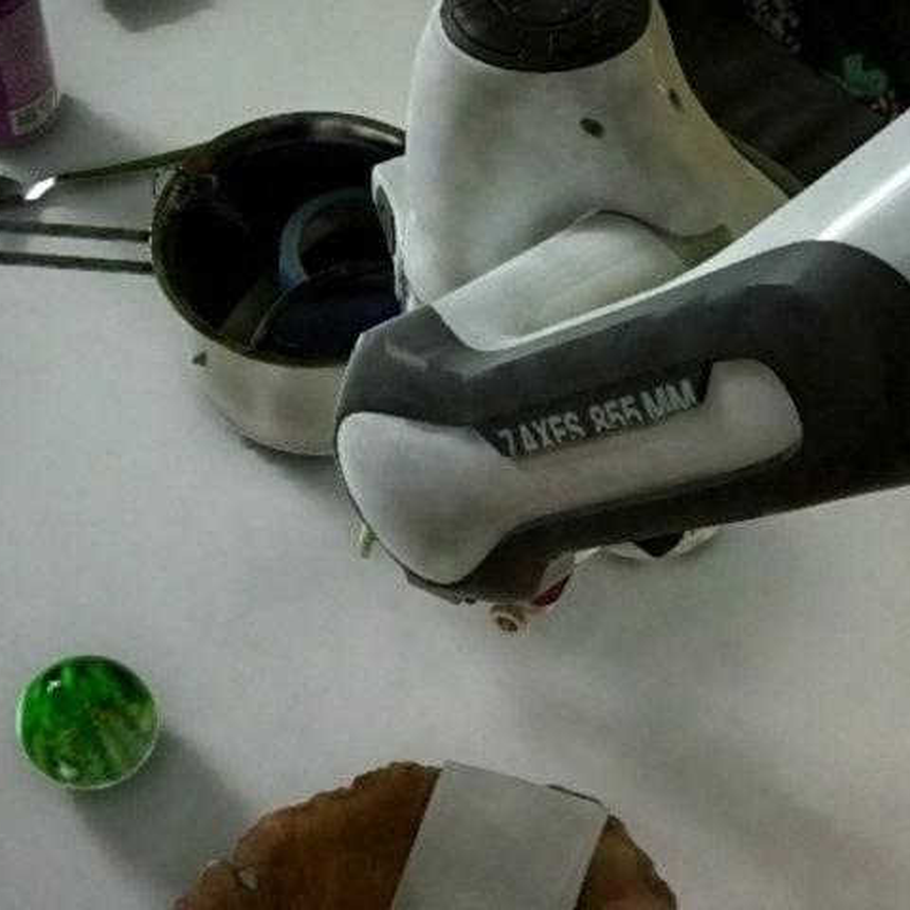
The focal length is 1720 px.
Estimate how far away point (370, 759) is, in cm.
86.4
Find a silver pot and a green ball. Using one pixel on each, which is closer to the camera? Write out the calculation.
Silver pot: at (294, 423), depth: about 92.0 cm
Green ball: at (99, 709), depth: about 81.0 cm
Depths: 81.0 < 92.0
Closer to the camera: green ball
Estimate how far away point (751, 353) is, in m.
0.386
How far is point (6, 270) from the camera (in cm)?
100.6
